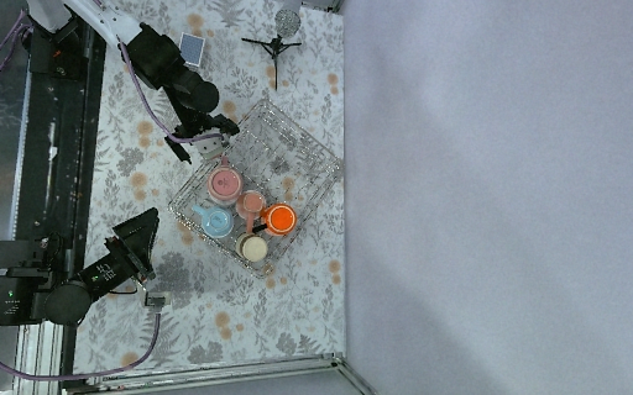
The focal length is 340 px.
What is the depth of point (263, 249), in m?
0.883
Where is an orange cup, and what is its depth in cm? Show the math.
Location: (283, 221)
Edge pixels: (261, 219), (296, 219)
Apparent size = 296 - 261 = 35 px
Physical size: about 9.8 cm
Distance = focal length * physical size / apparent size = 340 * 9.8 / 35 = 95.2 cm
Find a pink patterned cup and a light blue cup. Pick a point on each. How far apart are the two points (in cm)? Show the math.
Pink patterned cup: at (223, 191), depth: about 84.0 cm
Light blue cup: at (223, 221), depth: about 83.5 cm
Difference across the image: about 7.3 cm
Depth difference = 84.0 - 83.5 = 0.5 cm
Total distance = sqrt(difference across the image^2 + depth difference^2) = sqrt(7.3^2 + 0.5^2) = 7.3 cm
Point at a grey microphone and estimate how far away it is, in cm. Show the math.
Location: (286, 21)
Edge pixels: (274, 19), (300, 19)
Apparent size = 300 - 274 = 26 px
Physical size: about 4.9 cm
Distance = focal length * physical size / apparent size = 340 * 4.9 / 26 = 64.1 cm
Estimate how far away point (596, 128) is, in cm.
37.3
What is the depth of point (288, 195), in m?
1.034
